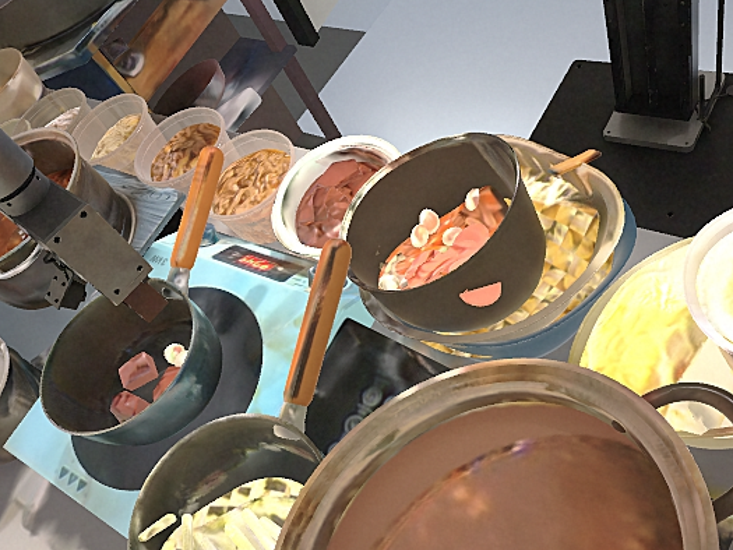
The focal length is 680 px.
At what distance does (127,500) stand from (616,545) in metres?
0.500

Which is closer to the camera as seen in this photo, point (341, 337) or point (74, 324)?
point (341, 337)

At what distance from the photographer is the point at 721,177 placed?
1.178 m

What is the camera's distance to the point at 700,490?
0.364 meters

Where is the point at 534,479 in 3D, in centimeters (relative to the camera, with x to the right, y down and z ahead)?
(11.5, 14.0, 44.7)

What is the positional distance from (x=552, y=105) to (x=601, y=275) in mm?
881

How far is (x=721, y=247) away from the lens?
50.1 cm

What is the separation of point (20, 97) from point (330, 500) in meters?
1.163

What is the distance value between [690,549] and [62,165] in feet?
3.105

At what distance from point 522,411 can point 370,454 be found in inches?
4.54

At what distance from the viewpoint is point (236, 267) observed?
827 millimetres

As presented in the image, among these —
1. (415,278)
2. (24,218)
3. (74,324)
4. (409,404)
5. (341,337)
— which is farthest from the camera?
(74,324)

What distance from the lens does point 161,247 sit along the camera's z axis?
0.898 metres

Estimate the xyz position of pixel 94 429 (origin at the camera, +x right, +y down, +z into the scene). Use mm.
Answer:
(-287, 166, 726)

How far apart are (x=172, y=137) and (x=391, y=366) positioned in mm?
583

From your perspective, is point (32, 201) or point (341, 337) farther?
point (341, 337)

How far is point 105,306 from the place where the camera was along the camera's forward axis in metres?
0.766

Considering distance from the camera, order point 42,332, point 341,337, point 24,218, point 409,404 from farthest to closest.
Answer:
point 42,332, point 341,337, point 24,218, point 409,404

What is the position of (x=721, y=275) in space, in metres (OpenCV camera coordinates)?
(0.260, 0.001, 0.484)

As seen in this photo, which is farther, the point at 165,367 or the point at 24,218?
the point at 165,367

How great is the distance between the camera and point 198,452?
62.3 centimetres

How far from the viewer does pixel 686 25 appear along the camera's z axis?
1.072 metres

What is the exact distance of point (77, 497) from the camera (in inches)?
28.46
